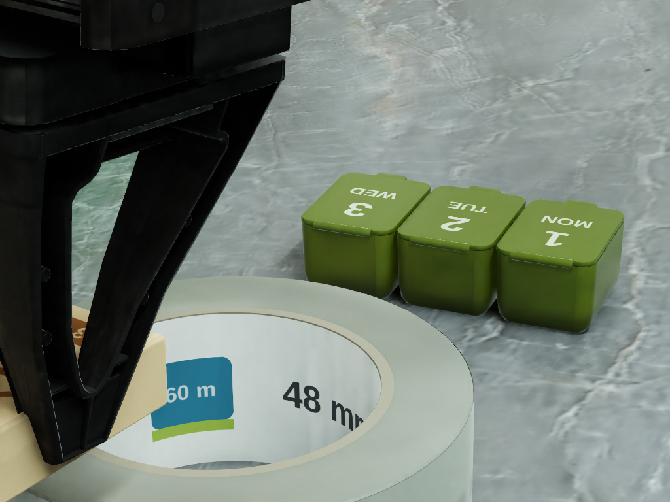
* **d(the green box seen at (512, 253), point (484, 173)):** 116 mm
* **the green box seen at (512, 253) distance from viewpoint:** 545 mm
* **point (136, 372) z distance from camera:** 370 mm
